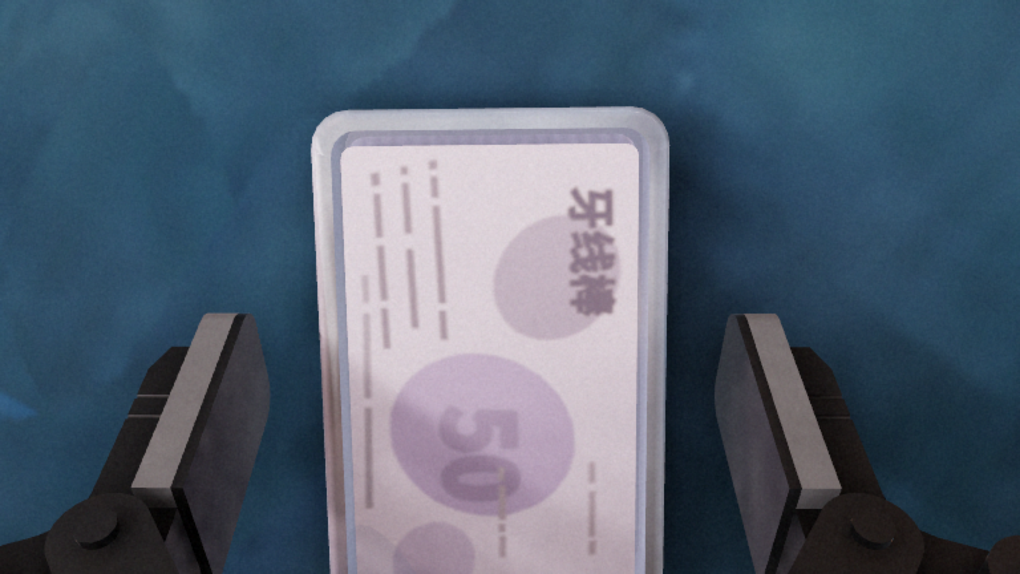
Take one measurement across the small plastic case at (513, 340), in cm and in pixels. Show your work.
Physical size ≈ 5.7 cm
Endpoints: (320, 340), (666, 340)
Size in pixels = 666 - 320 = 346 px
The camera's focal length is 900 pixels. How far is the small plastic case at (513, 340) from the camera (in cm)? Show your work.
Distance = focal length × physical size / size in pixels = 900 × 5.7 / 346 = 14.8 cm
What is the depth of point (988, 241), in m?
0.170
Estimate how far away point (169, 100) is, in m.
0.166
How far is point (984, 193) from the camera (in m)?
0.168
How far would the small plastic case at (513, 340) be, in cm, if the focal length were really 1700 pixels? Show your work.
Distance = focal length × physical size / size in pixels = 1700 × 5.7 / 346 = 28.0 cm
